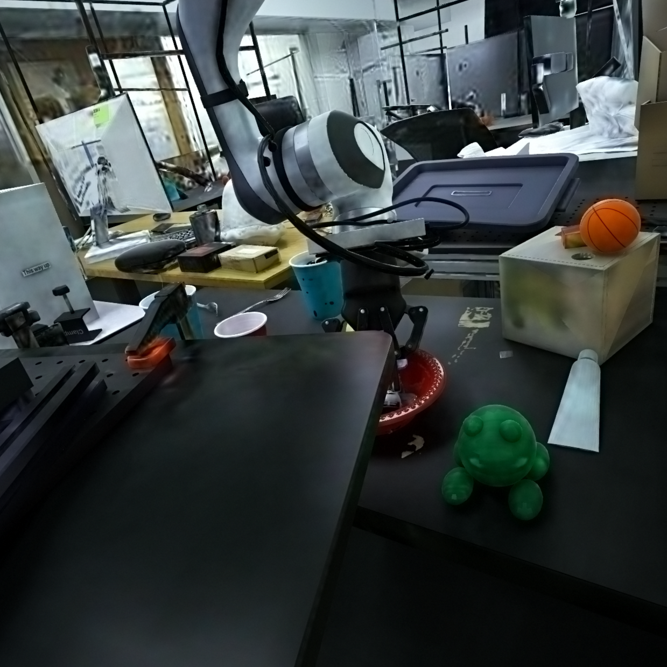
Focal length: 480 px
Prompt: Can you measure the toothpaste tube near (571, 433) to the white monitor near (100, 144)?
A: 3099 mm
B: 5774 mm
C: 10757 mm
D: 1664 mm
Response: D

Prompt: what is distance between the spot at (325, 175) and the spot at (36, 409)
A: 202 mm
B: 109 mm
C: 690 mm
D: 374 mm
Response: D

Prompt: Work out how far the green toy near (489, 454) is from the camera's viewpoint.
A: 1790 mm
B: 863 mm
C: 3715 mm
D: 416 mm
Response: D

